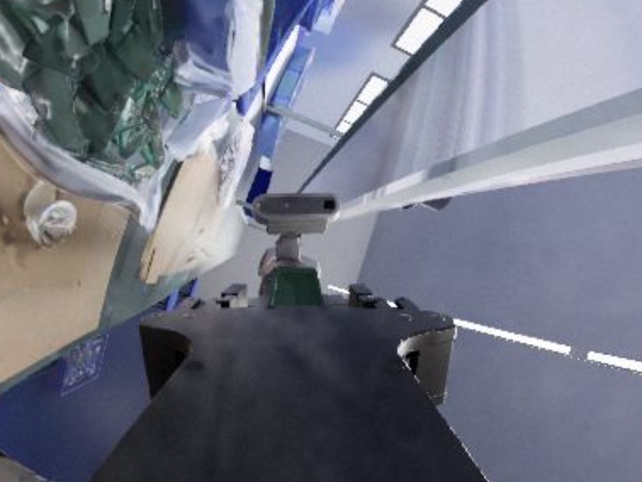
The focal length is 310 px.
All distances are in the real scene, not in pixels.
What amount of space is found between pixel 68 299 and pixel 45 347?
0.071 m

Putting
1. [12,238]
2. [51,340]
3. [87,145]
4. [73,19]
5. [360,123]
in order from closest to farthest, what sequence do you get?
[73,19]
[12,238]
[87,145]
[51,340]
[360,123]

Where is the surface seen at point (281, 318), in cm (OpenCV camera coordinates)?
(-1.1, 2.1, 8.3)

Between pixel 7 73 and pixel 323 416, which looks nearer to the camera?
pixel 323 416

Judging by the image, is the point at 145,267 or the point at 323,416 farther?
the point at 145,267

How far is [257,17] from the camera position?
232mm

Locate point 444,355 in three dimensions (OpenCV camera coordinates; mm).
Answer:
(33, 30, 74)

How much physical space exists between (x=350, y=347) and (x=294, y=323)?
0.021m

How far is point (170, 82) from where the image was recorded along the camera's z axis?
30.0 centimetres

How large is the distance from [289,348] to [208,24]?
329 millimetres

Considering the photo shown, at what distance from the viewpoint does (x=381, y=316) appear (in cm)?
8.5

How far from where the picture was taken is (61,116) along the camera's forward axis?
17.0cm

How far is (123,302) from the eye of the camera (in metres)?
0.515

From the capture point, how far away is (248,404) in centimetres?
4.0

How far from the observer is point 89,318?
370 mm

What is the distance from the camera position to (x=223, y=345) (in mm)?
62

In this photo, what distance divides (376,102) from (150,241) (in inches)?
37.29

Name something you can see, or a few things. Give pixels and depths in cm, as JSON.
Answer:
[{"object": "small clear round container", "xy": [56, 214], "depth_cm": 21.6}]
